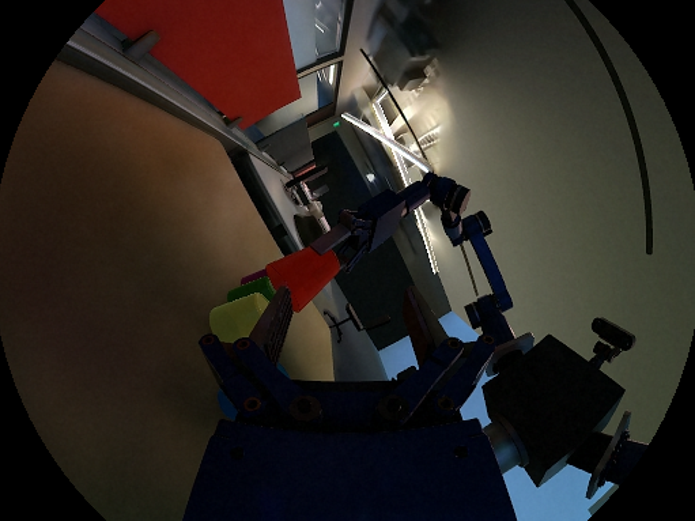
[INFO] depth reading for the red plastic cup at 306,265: 308 millimetres
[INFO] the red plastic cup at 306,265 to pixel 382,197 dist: 182 millimetres
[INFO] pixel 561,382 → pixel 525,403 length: 98 millimetres
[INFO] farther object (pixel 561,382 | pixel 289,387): Pixel 561,382
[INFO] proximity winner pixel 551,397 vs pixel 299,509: Pixel 299,509
